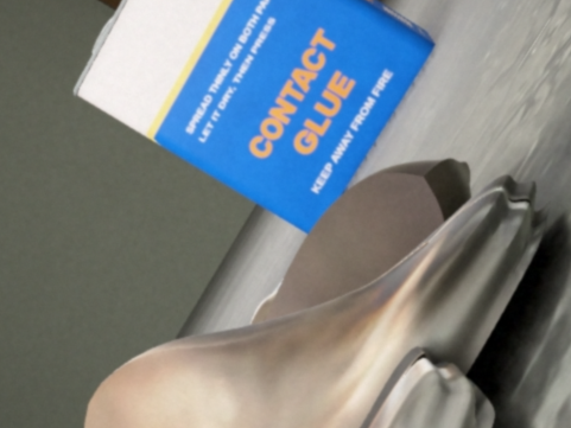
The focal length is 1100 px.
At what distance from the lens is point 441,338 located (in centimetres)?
29.3

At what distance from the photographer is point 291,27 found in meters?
1.010

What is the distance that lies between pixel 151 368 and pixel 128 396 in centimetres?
1.2

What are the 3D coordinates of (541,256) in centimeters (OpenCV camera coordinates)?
(7.9, 1.3, 33.6)

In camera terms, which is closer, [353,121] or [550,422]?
[550,422]

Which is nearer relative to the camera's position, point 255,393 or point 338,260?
point 255,393

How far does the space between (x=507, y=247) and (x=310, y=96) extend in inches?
29.12

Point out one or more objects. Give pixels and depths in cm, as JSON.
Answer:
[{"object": "shoe adhesive can", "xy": [222, 43], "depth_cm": 101.8}]

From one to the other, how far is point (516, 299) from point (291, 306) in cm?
10.9

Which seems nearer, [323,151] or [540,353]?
[540,353]

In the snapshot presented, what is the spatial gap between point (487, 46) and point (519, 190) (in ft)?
1.276

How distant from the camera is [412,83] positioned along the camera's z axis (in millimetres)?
1017

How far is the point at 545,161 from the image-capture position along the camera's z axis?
0.397 m

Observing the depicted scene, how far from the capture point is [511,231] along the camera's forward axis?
0.295 metres

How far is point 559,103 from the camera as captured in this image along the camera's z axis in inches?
16.80

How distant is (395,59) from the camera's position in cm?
100.8

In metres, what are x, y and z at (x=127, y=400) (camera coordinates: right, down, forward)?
(-0.052, 0.061, 0.362)

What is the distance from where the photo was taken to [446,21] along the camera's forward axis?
1040 millimetres
